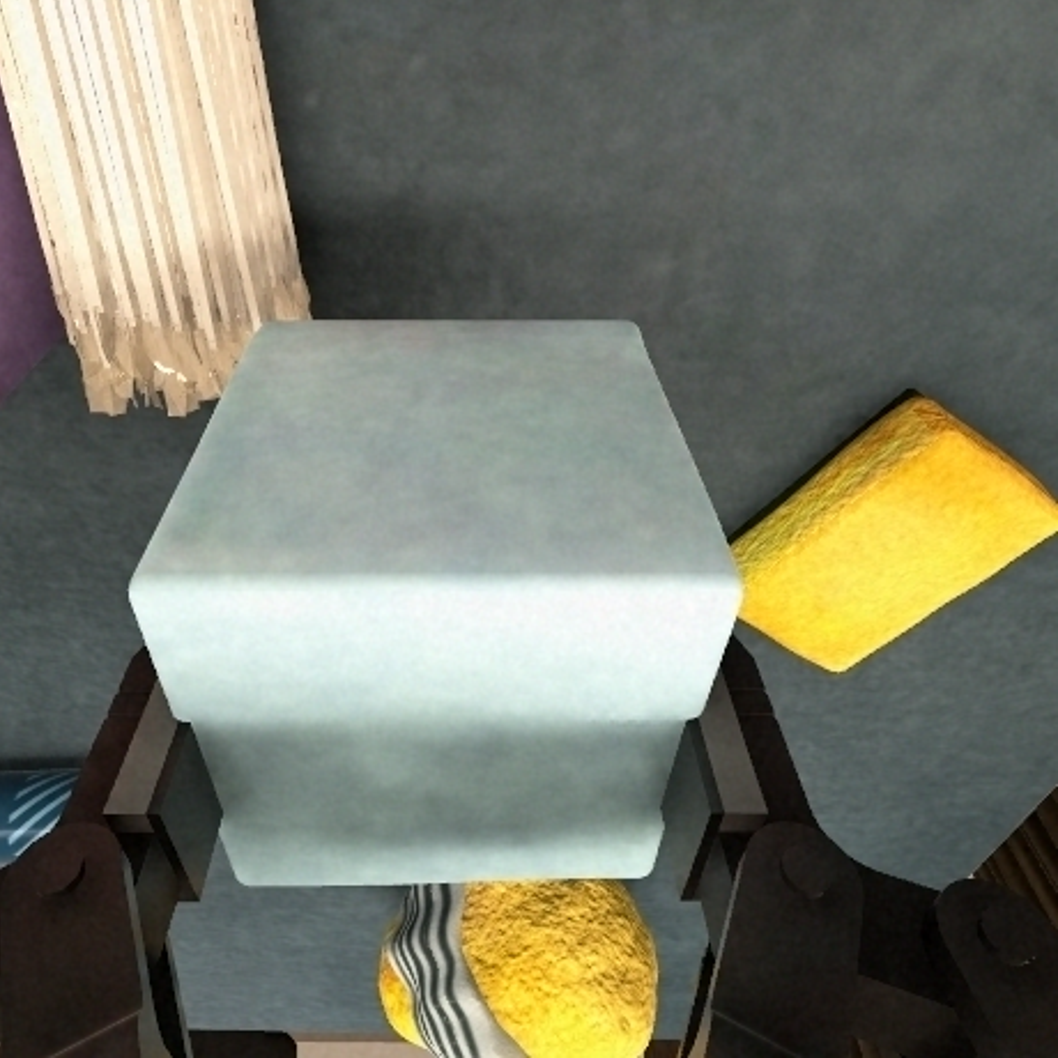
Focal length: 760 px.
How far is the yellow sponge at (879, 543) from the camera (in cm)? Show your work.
Actual size ≈ 10.1 cm
Edge pixels: (768, 636), (998, 446)
Apparent size = √((998 − 768)² + (636 − 446)²) = 298 px
Depth = focal length × actual size / apparent size = 760 × 10.1 / 298 = 25.8 cm
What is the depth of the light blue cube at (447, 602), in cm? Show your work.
Actual size ≈ 6.8 cm
Edge pixels: (131, 602), (740, 602)
Apparent size = 740 − 131 = 609 px
Depth = focal length × actual size / apparent size = 760 × 6.8 / 609 = 8.5 cm
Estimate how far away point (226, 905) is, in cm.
49.9
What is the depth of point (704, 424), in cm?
26.9
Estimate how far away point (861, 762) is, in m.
0.397
